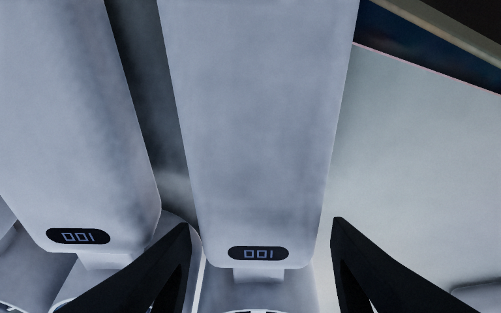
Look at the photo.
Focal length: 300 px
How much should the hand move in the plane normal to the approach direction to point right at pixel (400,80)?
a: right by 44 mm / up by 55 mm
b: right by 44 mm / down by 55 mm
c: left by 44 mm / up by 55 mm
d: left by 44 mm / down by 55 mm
a
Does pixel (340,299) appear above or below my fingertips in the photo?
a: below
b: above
a
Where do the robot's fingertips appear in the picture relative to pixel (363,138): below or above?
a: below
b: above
a
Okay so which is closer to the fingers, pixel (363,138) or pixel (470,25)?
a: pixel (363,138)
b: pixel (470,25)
a
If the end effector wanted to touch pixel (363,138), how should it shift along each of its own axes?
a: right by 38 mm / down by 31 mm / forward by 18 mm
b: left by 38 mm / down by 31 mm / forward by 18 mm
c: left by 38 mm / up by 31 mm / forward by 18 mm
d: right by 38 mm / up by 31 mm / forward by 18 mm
d
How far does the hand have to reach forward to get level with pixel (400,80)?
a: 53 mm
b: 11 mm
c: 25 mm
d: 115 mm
b
